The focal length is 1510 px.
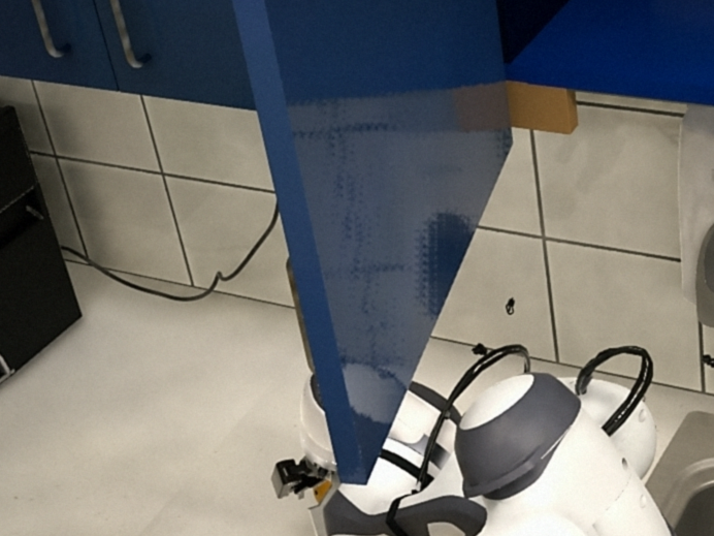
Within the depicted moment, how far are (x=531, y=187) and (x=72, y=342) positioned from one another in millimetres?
767

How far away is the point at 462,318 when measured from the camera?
2.050m

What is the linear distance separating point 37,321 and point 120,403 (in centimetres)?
20.5

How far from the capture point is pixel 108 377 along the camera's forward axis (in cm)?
215.2

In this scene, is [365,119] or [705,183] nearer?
[365,119]

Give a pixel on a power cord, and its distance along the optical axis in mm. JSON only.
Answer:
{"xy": [221, 278], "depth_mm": 2136}

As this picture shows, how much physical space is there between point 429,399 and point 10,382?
2.859ft

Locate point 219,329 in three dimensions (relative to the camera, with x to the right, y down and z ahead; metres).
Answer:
(-0.200, 0.090, 2.205)

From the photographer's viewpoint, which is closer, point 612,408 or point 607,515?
point 607,515

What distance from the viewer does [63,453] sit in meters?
2.026

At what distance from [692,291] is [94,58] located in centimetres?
71.2

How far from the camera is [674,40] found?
52.10 inches

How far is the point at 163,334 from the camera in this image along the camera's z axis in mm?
2219

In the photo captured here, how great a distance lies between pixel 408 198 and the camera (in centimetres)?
107.7

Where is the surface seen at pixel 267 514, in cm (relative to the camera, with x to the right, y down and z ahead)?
(-10.9, 30.2, 186.1)

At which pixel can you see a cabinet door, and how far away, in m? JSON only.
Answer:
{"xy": [404, 128], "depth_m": 1.064}

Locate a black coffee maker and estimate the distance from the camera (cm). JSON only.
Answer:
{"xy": [13, 242], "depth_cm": 213.7}

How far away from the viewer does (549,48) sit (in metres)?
1.350

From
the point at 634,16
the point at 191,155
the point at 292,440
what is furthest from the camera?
the point at 191,155

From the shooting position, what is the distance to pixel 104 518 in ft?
6.250
